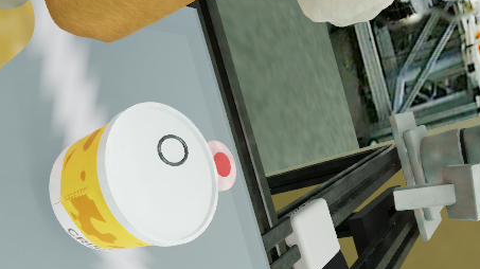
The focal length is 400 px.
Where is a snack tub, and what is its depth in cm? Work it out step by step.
Pixel: (141, 163)
Endpoints: (68, 232), (207, 143)
Apparent span = √((207 - 68)² + (232 - 143)²) = 165 px
Real span ≈ 8.0 cm
Distance = focal length · real span / apparent span = 400 · 8.0 / 165 = 19.4 cm
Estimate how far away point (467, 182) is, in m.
0.397
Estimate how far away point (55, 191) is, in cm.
18.7
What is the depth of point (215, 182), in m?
0.212
